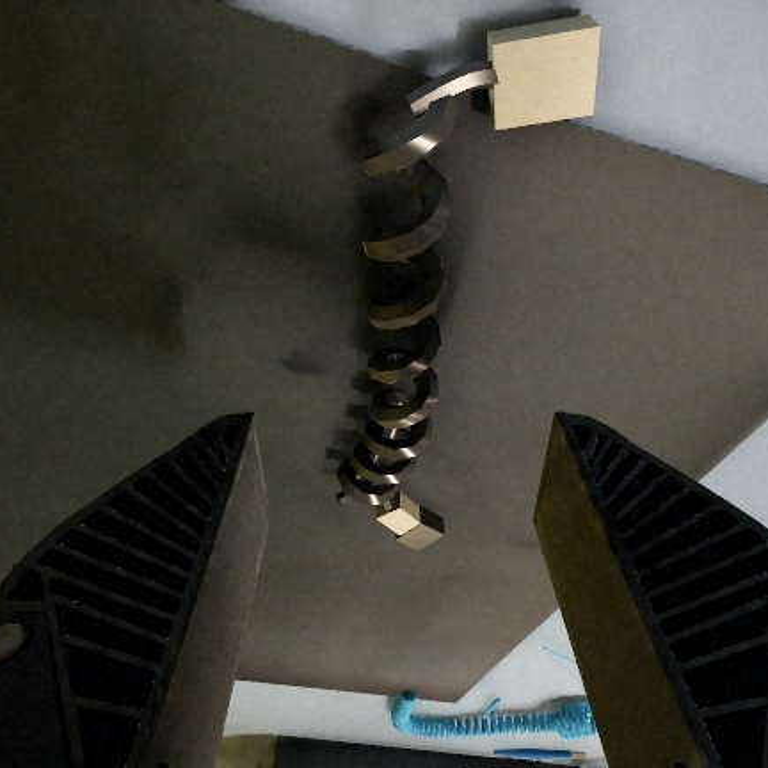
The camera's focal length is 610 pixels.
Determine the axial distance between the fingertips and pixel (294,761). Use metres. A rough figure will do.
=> 0.09 metres.
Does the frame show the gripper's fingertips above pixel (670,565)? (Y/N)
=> Y.
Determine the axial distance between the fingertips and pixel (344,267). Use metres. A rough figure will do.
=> 0.03 metres.
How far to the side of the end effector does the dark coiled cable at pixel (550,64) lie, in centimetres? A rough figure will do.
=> Right 3 centimetres.
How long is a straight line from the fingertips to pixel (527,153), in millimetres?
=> 63 millimetres.
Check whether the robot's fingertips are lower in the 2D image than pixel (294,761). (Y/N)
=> N.
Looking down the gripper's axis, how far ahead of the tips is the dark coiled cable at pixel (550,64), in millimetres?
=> 14 millimetres.
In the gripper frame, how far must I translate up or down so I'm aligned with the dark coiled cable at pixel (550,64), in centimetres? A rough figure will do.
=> Up 7 centimetres.
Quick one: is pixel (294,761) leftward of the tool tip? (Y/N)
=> Y.
